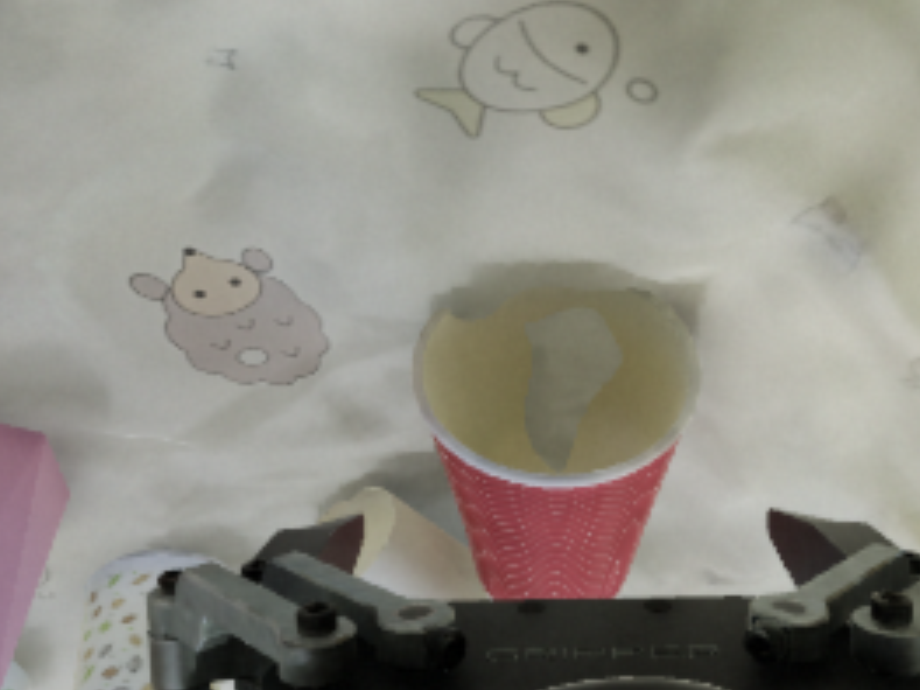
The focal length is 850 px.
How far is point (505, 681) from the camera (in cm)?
11.2
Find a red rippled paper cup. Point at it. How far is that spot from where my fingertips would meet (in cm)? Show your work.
Where the fingertips would meet: at (564, 506), depth ≈ 23.1 cm
Red rippled paper cup: at (638, 422), depth ≈ 31.8 cm
Ahead = object depth − fingertip depth = 31.8 − 23.1 = 8.7 cm
Right of the fingertips ≈ 3.0 cm
Down from the fingertips ≈ -1.6 cm
Distance = √(ahead² + right² + down²) = √(8.7² + 3.0² + (-1.6)²) = 9.3 cm
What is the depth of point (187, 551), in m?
0.36
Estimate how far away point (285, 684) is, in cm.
11.1
